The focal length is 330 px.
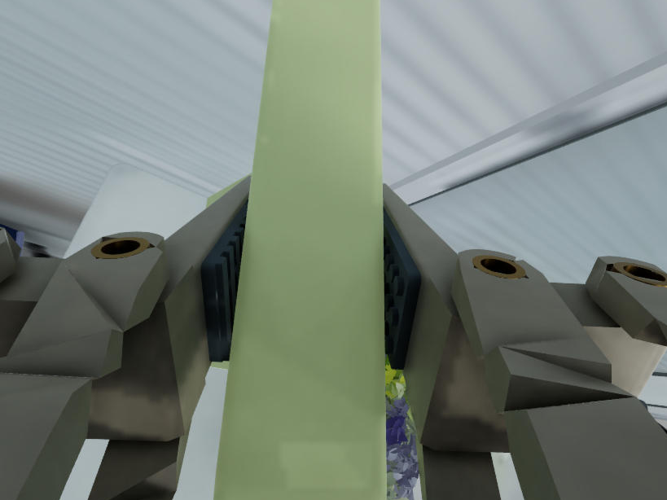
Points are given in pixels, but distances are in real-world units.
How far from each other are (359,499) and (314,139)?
2.47 inches

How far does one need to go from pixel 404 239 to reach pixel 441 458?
34mm

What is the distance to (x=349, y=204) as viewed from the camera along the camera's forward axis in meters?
0.064

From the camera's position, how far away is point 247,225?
0.062m

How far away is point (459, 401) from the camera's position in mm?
44

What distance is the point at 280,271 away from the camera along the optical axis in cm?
6.0

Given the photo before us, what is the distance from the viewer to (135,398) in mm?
42

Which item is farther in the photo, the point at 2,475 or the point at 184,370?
the point at 184,370

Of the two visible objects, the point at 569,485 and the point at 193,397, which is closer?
the point at 569,485

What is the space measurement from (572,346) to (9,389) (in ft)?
0.135

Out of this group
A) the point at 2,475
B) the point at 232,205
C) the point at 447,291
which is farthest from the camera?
the point at 232,205

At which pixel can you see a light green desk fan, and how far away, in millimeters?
[306, 386], 55 millimeters

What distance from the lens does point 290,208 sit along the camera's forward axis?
0.063m

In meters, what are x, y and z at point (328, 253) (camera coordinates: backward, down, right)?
(-0.061, 0.000, -0.001)

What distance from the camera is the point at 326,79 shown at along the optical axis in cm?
7.2

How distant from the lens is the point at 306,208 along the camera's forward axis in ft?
0.208

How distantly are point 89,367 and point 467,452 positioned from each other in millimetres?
48

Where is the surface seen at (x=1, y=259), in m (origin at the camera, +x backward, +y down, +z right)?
(-0.037, 0.001, -0.038)
